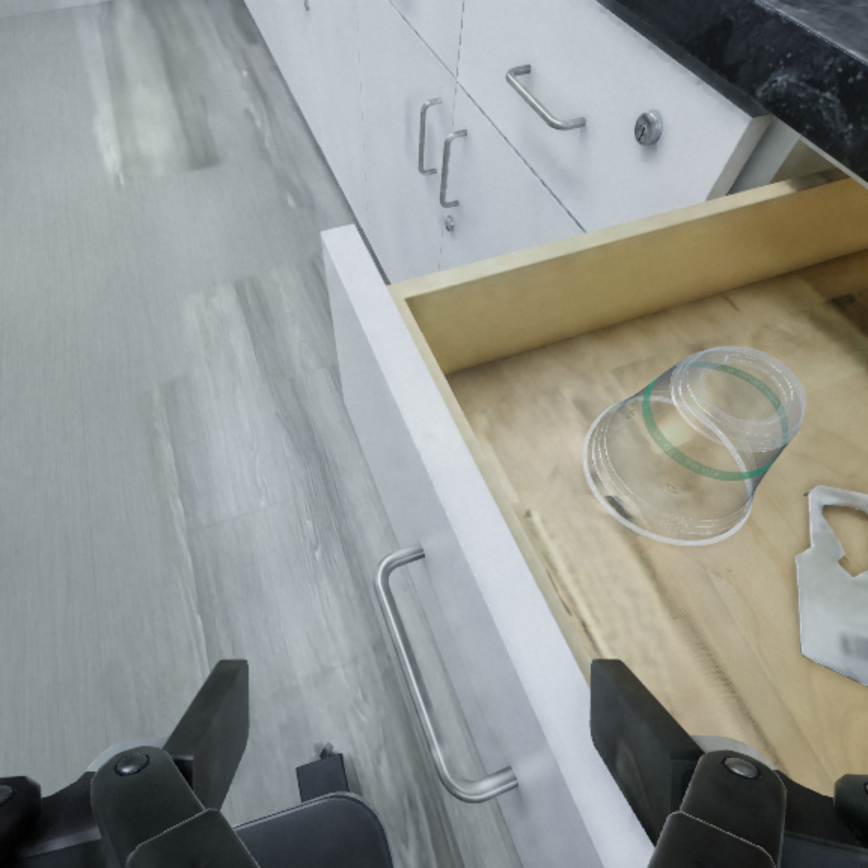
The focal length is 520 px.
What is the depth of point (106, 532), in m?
1.042
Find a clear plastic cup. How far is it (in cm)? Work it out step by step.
Pixel: (641, 446)
Edge pixels: (634, 531), (742, 346)
Size in pixels = sqrt((742 - 634)^2 + (531 - 346)^2) = 214 px
True size ≈ 10.9 cm
Distance = focal length * true size / size in pixels = 520 * 10.9 / 214 = 26.5 cm
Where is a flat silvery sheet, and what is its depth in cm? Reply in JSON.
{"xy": [852, 636], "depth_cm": 25.8}
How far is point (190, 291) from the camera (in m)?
1.387
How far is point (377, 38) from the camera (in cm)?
85.9
